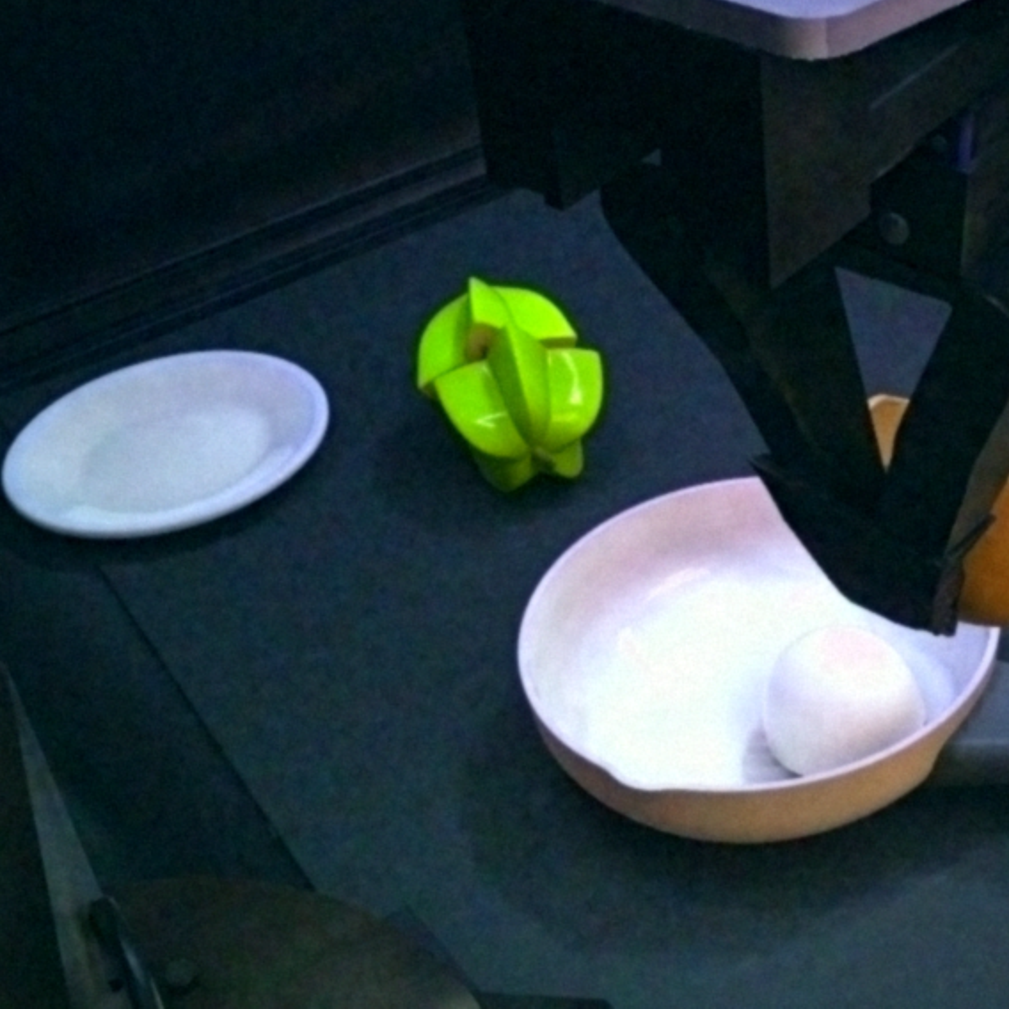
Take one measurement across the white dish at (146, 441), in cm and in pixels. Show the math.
Actual size ≈ 10.0 cm
Edges: (3, 491), (326, 398)
Size in pixels = √((326 − 3)² + (491 − 398)²) = 336 px
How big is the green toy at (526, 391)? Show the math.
Actual size ≈ 4.7 cm
Edges: (494, 337), (577, 474)
Size in pixels = √((577 − 494)² + (474 − 337)²) = 160 px
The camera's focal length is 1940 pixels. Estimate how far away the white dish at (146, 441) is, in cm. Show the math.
Distance from the camera = focal length × actual size / size in pixels = 1940 × 10.0 / 336 = 57.7 cm
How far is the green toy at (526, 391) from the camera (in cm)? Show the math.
Distance from the camera = focal length × actual size / size in pixels = 1940 × 4.7 / 160 = 57.0 cm
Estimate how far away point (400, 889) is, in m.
0.448
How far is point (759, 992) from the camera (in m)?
0.415
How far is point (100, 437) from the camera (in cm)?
61.8
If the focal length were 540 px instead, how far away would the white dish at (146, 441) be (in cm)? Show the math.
Distance from the camera = focal length × actual size / size in pixels = 540 × 10.0 / 336 = 16.1 cm
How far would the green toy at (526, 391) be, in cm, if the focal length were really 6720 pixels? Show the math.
Distance from the camera = focal length × actual size / size in pixels = 6720 × 4.7 / 160 = 197.4 cm
